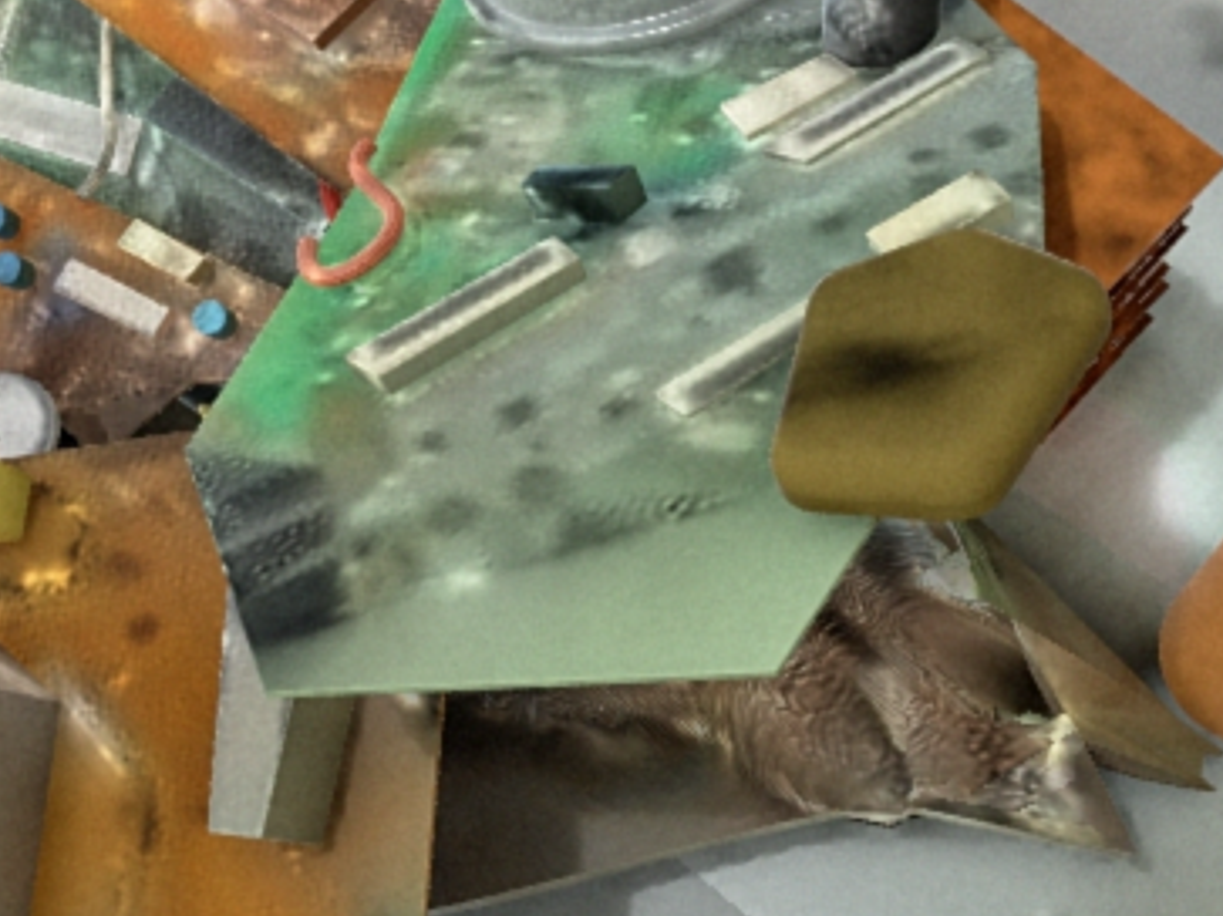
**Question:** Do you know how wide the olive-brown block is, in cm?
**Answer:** Roughly 4.0 cm.

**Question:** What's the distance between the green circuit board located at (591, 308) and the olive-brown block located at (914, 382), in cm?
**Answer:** Roughly 6.5 cm.

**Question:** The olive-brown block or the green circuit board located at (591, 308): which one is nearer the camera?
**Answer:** The olive-brown block.

